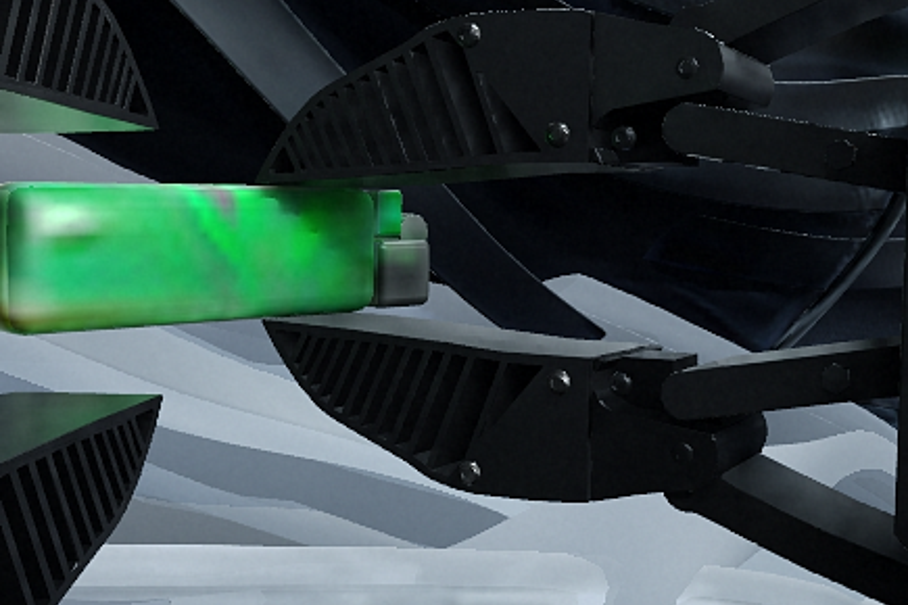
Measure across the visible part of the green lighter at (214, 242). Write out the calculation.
Real size ≈ 2.2 cm
Opposite edges: (214, 185), (214, 321)
Apparent size = 321 - 185 = 136 px
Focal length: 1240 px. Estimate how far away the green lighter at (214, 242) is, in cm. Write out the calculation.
Depth = focal length × real size / apparent size = 1240 × 2.2 / 136 = 20.1 cm
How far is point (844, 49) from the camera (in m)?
0.477
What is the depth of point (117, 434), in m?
0.165
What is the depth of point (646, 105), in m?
0.181
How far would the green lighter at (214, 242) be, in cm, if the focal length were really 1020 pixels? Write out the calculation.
Depth = focal length × real size / apparent size = 1020 × 2.2 / 136 = 16.5 cm
